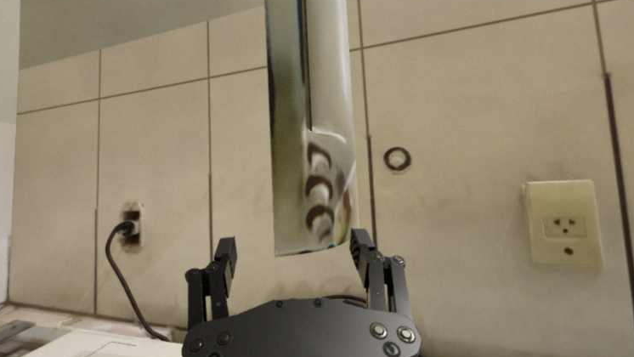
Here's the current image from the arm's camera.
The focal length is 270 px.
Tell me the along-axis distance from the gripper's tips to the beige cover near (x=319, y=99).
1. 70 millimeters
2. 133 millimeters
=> 1
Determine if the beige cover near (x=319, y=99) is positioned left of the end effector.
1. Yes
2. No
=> 2
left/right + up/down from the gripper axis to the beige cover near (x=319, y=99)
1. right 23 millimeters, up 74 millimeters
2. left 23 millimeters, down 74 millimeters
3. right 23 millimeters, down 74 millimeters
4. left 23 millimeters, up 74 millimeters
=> 1
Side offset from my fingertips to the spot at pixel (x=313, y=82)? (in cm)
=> right 1.9 centimeters
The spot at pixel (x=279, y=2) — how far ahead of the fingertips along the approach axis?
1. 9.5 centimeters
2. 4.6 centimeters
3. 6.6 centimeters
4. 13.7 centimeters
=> 3
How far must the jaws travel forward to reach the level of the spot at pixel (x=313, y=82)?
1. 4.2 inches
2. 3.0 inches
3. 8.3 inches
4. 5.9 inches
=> 2
